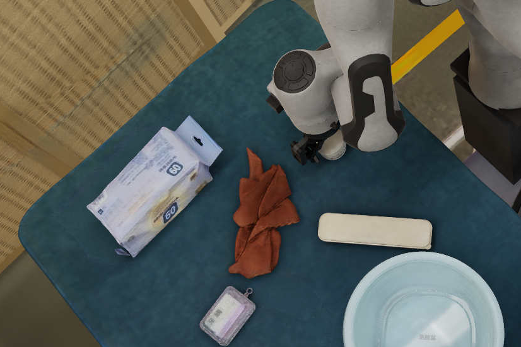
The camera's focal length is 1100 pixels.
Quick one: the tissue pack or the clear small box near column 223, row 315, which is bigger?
The tissue pack

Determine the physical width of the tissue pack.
0.4 ft

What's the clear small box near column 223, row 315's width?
0.2 ft

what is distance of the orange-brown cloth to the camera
6.5 ft

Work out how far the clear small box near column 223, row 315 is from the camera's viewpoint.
6.3 ft

